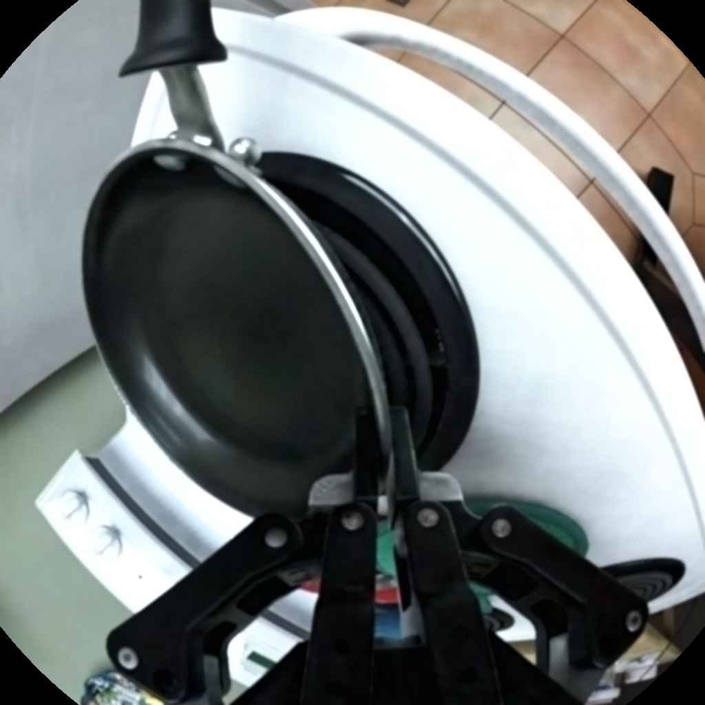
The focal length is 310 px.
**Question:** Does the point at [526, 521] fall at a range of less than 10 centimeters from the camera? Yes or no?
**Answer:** Yes.

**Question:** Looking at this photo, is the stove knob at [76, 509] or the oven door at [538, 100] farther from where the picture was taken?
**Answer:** The stove knob is further.

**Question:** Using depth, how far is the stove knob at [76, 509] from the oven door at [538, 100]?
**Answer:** I get 64.6 centimeters.

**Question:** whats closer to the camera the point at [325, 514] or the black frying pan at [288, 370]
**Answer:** The nearer one is the point at [325, 514].

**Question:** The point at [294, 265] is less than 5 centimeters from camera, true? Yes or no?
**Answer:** No.

